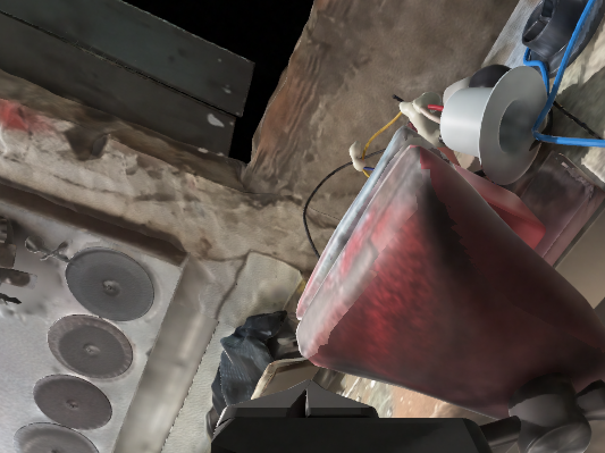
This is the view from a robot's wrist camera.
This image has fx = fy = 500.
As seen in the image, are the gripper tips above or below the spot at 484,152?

Below

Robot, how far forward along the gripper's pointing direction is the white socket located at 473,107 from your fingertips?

99 mm

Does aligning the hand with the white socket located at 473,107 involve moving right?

Yep

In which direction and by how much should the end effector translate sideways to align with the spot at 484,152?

Right: 94 mm

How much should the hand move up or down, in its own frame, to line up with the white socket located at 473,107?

Up: 125 mm

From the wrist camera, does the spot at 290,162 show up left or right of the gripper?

Left

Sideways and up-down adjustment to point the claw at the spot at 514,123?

Right: 122 mm, then up: 116 mm

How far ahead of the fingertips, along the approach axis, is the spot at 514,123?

115 mm

